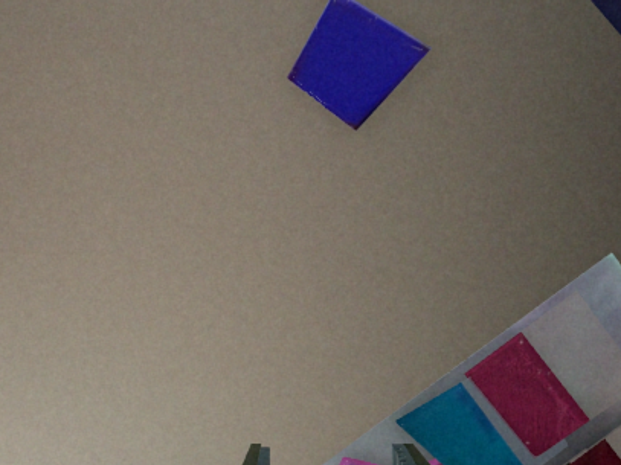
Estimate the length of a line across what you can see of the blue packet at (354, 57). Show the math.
Real size ~ 4.3 cm
Edge pixels: (320, 103), (384, 18)
Size in pixels = sqrt((384 - 320)**2 + (103 - 18)**2) = 106 px
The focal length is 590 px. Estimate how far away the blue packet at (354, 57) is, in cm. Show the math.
Depth = focal length * real size / size in pixels = 590 * 4.3 / 106 = 23.9 cm
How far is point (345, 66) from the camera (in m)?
0.251
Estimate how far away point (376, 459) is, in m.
0.306
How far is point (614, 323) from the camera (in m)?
0.286
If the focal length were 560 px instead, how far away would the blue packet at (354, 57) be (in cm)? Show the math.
Depth = focal length * real size / size in pixels = 560 * 4.3 / 106 = 22.7 cm
